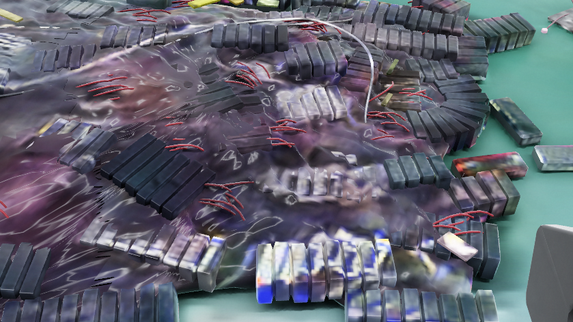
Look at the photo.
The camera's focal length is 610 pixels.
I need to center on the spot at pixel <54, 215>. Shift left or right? Left.
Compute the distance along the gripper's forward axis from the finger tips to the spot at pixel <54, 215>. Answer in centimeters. It's 8.2cm.
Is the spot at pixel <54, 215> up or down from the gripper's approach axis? Move down.
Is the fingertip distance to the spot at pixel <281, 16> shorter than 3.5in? no
